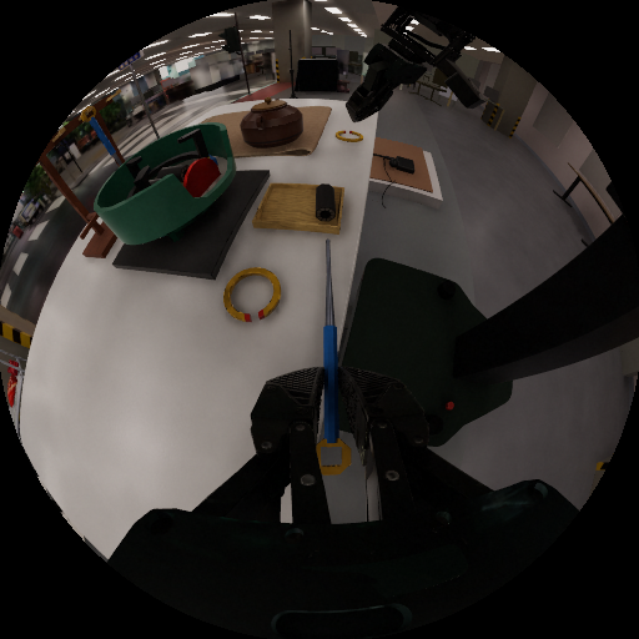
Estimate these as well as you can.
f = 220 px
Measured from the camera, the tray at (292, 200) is 25.0 cm away.
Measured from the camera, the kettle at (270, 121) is 25.5 cm away.
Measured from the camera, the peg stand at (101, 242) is 22.9 cm away.
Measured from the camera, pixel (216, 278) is 21.4 cm away.
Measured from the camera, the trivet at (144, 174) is 13.1 cm away.
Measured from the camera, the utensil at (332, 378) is 14.8 cm away.
